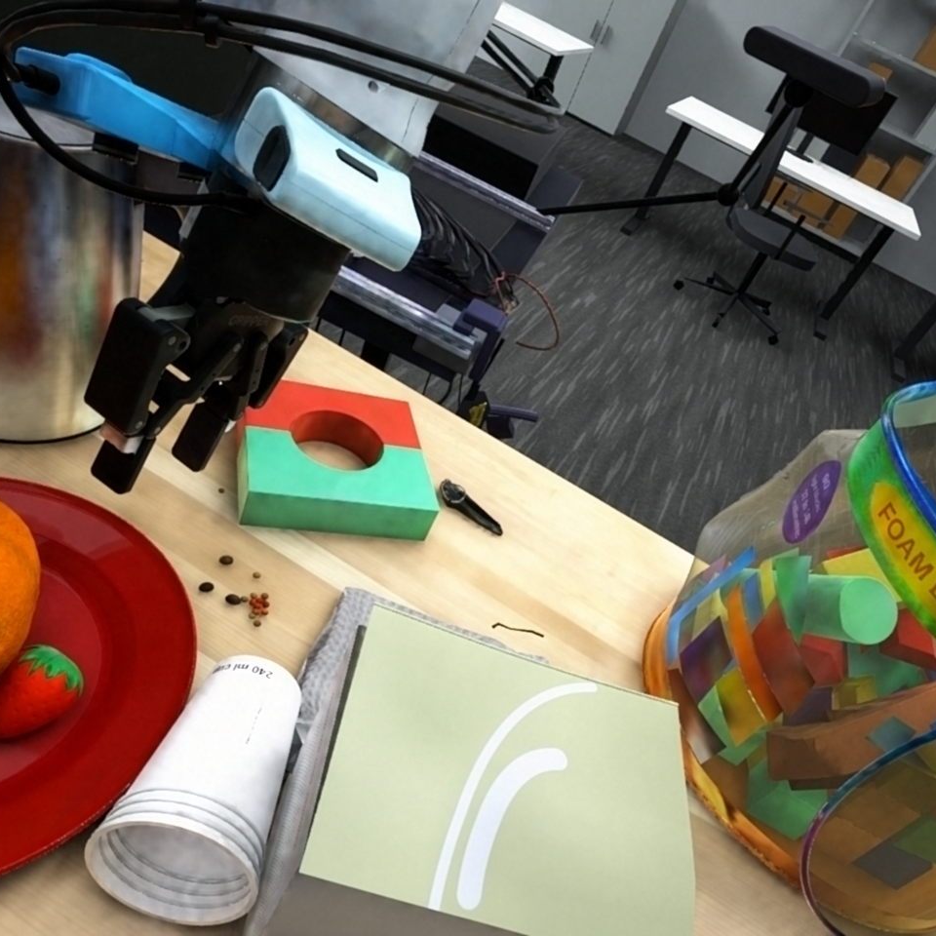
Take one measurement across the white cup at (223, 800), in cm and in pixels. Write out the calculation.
Real size: about 6.8 cm
Opposite edges: (155, 751), (268, 833)
Size in the image = sqrt((268 - 155)^2 + (833 - 751)^2) = 140 px
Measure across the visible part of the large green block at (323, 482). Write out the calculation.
Real size: about 15.5 cm
Opposite edges: (238, 475), (434, 492)
Size in the image = sqrt((434 - 238)^2 + (492 - 475)^2) = 197 px
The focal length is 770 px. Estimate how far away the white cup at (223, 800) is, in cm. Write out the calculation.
Depth = focal length * real size / size in the image = 770 * 6.8 / 140 = 37.4 cm
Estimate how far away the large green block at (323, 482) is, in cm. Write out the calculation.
Depth = focal length * real size / size in the image = 770 * 15.5 / 197 = 60.6 cm
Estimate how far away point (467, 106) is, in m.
0.293
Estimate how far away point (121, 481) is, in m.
0.392
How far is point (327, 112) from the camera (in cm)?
32.9
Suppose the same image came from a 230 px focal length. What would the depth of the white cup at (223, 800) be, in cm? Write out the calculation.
Depth = focal length * real size / size in the image = 230 * 6.8 / 140 = 11.2 cm
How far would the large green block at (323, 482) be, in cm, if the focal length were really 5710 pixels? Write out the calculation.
Depth = focal length * real size / size in the image = 5710 * 15.5 / 197 = 449.3 cm
